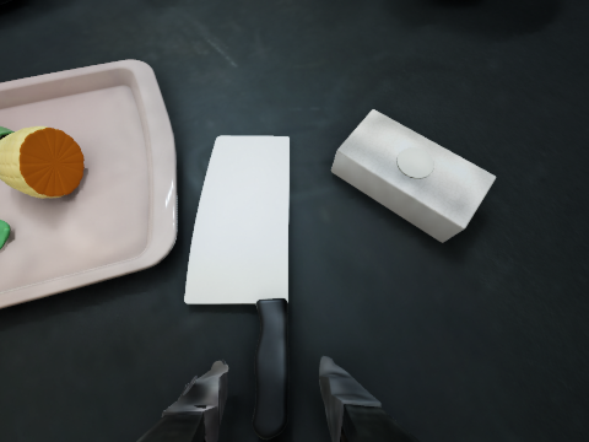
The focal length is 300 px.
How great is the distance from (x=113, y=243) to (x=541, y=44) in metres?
0.318

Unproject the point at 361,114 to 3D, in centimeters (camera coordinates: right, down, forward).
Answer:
(4.2, -6.9, 20.0)

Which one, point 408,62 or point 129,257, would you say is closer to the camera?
point 129,257

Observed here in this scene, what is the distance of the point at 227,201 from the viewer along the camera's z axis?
6.53 inches

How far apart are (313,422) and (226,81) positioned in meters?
0.208

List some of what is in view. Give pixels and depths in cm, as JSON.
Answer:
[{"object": "cleaver", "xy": [237, 271], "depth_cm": 14.9}]

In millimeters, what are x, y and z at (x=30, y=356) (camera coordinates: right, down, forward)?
(-127, 65, 133)

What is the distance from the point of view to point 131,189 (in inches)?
6.58

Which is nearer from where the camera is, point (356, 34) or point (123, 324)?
point (123, 324)

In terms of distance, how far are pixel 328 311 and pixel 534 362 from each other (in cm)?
9.5

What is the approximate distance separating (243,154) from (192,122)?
45 mm

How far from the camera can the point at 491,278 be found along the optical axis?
162 mm

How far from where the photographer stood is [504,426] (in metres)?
0.136

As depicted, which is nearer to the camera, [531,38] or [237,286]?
[237,286]

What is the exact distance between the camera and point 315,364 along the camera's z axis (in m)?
0.140

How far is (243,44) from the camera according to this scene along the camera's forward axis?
0.727 ft

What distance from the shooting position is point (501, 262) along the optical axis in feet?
0.542

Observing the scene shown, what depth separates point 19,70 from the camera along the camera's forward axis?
203 mm
